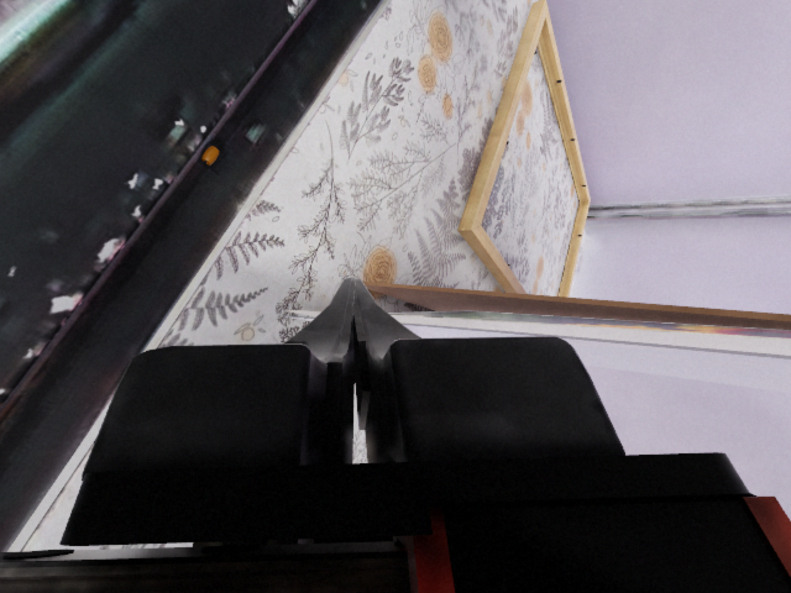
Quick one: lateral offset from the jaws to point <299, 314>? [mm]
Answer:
Left: 34 mm.
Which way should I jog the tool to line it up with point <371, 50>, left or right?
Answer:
Right.
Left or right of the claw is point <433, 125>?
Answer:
Right.
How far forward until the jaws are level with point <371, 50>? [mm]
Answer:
178 mm.
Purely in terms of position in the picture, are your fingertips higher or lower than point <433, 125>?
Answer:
Lower.
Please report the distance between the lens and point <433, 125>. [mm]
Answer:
288 mm.
